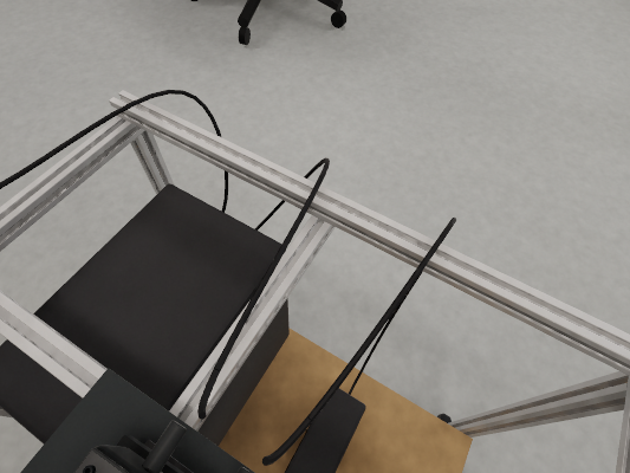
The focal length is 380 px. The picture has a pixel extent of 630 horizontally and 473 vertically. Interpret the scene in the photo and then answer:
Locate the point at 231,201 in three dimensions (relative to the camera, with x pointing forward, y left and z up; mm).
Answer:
(997, 222, 92)

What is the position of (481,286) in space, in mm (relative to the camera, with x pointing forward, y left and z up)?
(291, -127, -38)

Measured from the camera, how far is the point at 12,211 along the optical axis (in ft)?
1.10

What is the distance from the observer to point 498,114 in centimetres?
122.5

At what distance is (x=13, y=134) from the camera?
108.9cm

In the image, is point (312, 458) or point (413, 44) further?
point (413, 44)

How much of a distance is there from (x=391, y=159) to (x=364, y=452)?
781mm

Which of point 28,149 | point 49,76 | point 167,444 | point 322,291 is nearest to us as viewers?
point 167,444

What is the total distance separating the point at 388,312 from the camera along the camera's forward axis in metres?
0.24

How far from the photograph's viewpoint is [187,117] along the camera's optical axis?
1.16 meters

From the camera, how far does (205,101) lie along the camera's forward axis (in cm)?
119.8

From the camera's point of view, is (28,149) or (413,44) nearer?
(28,149)

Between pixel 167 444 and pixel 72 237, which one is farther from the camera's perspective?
pixel 72 237

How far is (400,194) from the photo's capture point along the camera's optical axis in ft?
3.40

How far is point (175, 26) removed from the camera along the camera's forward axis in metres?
1.41

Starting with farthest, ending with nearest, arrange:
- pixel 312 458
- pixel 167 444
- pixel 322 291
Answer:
1. pixel 322 291
2. pixel 312 458
3. pixel 167 444

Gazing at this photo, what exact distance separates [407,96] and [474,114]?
22.0 cm

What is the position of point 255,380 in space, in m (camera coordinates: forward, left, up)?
(0.567, 0.089, -0.216)

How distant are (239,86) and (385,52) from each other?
1.803 feet

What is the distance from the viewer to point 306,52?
4.446 feet

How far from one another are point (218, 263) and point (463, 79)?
1.25 meters

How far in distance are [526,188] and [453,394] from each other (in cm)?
62.1

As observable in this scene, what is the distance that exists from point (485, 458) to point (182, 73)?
1343mm
